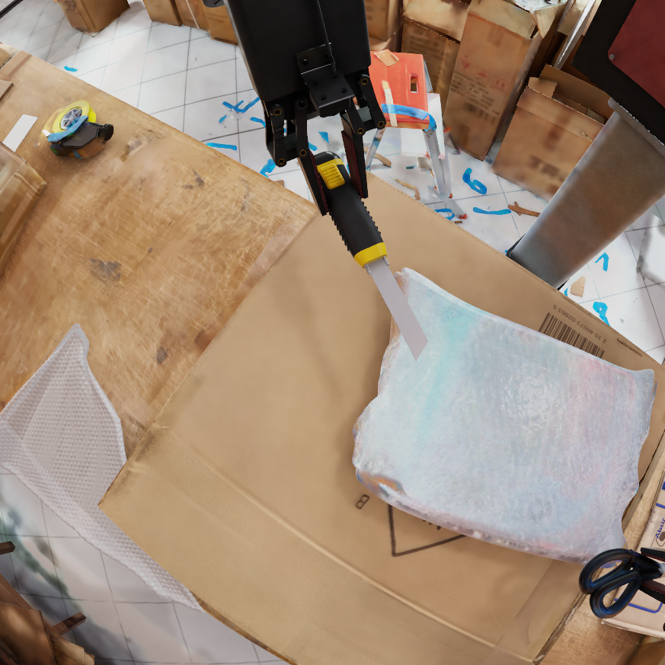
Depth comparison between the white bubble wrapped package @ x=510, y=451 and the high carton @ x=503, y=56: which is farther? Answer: The high carton
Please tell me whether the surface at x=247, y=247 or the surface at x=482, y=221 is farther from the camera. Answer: The surface at x=482, y=221
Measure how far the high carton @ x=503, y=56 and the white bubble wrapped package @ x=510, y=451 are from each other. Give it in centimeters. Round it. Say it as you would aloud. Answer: One hundred forty-nine centimetres
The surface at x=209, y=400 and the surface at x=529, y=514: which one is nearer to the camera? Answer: The surface at x=529, y=514
